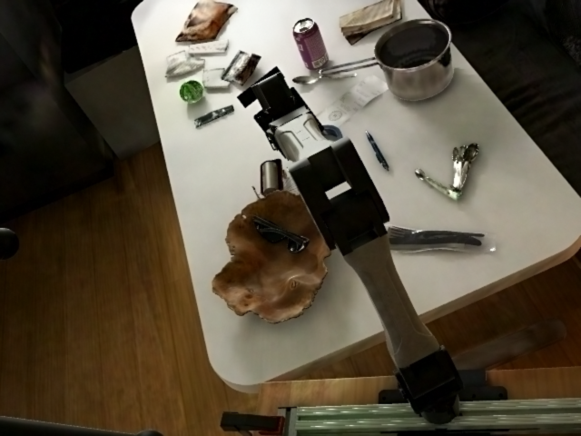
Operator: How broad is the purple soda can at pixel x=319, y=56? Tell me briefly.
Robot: Around 0.07 m across.
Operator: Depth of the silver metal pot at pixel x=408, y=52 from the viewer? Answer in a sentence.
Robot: The camera is 1.60 m from the silver metal pot at pixel x=408, y=52.
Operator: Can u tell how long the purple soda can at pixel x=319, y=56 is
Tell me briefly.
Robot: around 0.13 m
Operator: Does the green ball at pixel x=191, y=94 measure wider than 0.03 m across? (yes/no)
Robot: yes
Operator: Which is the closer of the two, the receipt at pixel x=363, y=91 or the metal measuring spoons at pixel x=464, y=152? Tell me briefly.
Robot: Going with the metal measuring spoons.
